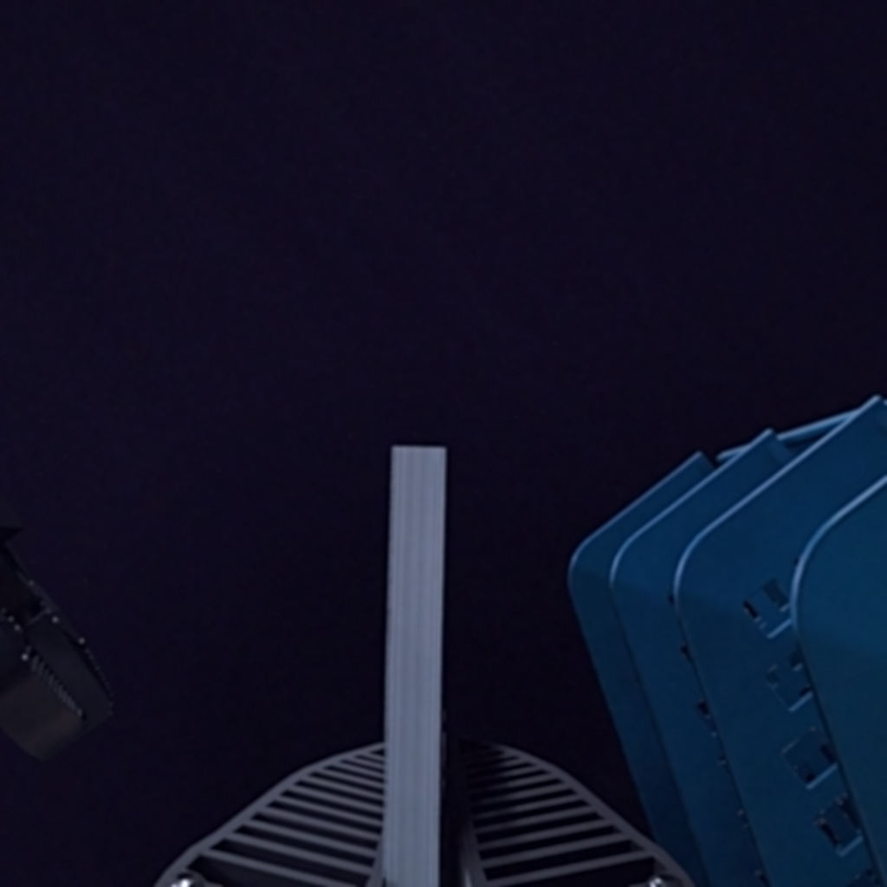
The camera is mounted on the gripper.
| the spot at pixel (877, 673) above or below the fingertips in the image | above |
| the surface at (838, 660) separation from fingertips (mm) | 93 |
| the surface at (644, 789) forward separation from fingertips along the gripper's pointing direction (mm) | 277 |
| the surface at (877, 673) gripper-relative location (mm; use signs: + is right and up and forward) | 84, 4, 52 |
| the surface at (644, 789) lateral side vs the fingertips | right |
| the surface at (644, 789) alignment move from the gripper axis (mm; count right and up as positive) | 85, -123 |
